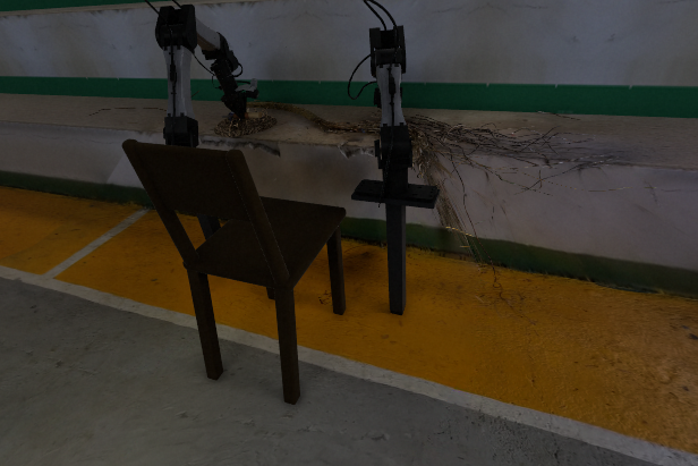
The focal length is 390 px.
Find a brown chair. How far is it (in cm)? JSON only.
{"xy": [215, 185], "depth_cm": 69.2}
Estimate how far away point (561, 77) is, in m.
1.350
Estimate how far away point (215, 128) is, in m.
1.510
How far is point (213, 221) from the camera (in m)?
1.273
